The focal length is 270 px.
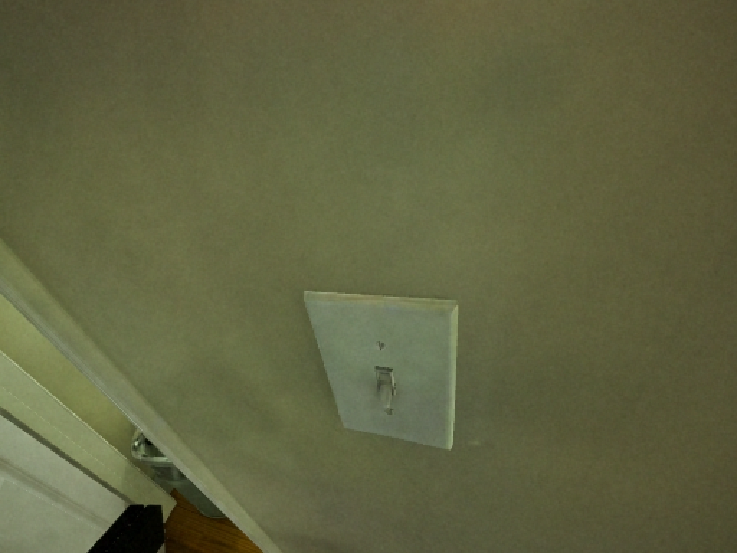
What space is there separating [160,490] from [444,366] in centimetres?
171.3

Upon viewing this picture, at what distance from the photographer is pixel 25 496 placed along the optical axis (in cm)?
72.0

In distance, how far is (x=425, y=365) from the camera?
5.78 inches

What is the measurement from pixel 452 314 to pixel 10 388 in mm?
1302

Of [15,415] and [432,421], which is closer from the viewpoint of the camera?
[432,421]

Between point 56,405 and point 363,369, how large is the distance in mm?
1292

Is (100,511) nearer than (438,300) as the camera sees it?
No

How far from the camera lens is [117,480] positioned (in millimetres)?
1054

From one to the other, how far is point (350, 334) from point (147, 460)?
1354mm

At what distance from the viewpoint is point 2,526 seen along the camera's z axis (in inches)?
25.25

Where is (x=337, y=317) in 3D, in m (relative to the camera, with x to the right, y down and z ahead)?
(-0.016, 0.022, 0.145)

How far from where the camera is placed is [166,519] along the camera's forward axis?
124.5 cm

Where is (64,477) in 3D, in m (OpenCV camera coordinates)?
(-0.953, 0.629, 0.854)

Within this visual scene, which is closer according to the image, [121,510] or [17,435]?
[17,435]

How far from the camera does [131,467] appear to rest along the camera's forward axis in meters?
1.105

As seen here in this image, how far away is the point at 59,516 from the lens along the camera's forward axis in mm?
785

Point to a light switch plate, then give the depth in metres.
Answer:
(351, 321), 0.144 metres

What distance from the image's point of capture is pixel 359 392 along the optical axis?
0.178 metres
